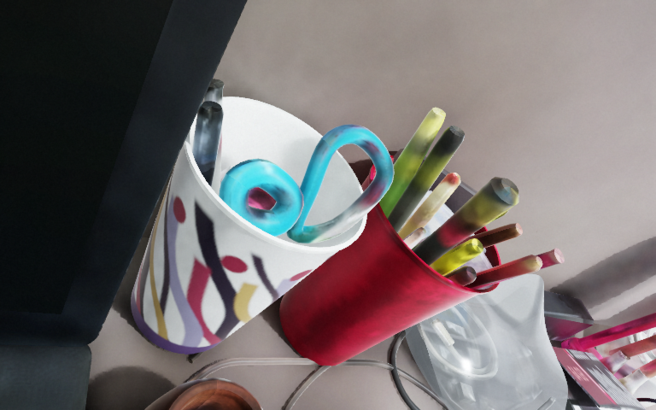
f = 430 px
| farther item, the pencils near 435,199 vs the green grey pen near 446,152 | pencils |
| farther item, the surface at 401,219 vs the teal scissors near 272,181 | surface at 401,219 |
| farther item, the surface at 305,28 vs the surface at 33,17 | surface at 305,28 |
| farther item, the surface at 278,17 vs the surface at 141,12 | surface at 278,17 |
